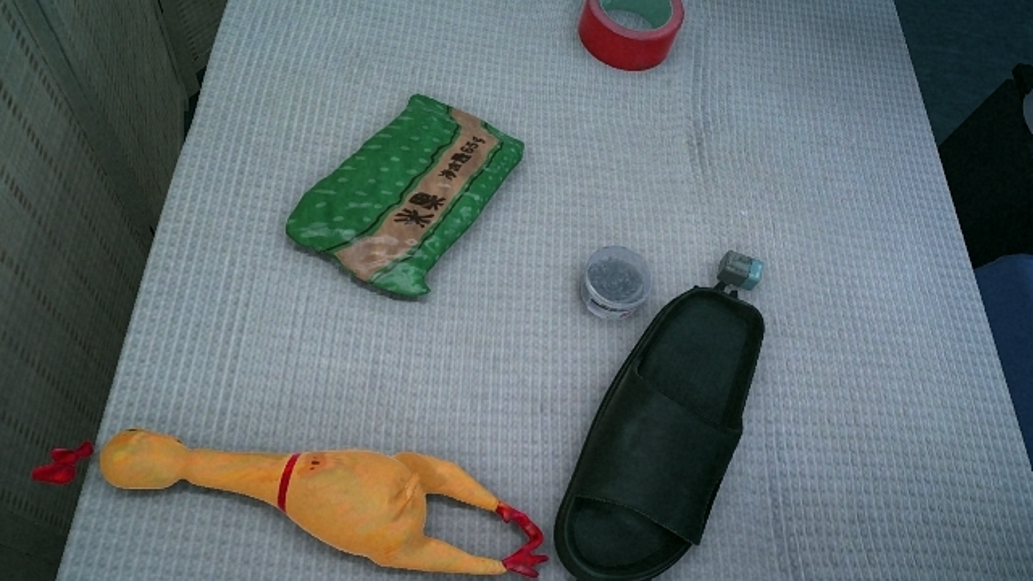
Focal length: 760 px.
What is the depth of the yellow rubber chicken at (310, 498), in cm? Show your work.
Physical size ≈ 30.0 cm
Edges: (105, 476), (535, 524)
Size in pixels = √((535 − 105)² + (524 − 476)²) = 433 px
Distance from the camera = focal length × physical size ÷ size in pixels = 760 × 30.0 ÷ 433 = 52.7 cm
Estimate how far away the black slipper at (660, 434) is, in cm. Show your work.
Physical size ≈ 10.8 cm
Edges: (597, 410), (730, 461)
Size in pixels = √((730 − 597)² + (461 − 410)²) = 142 px
Distance from the camera = focal length × physical size ÷ size in pixels = 760 × 10.8 ÷ 142 = 57.8 cm
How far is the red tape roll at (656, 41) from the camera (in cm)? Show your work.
Physical size ≈ 10.2 cm
Edges: (579, 35), (676, 35)
Size in pixels = 676 − 579 = 97 px
Distance from the camera = focal length × physical size ÷ size in pixels = 760 × 10.2 ÷ 97 = 79.9 cm
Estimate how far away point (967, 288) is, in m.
0.748
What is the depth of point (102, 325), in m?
0.992
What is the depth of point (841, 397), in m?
0.670
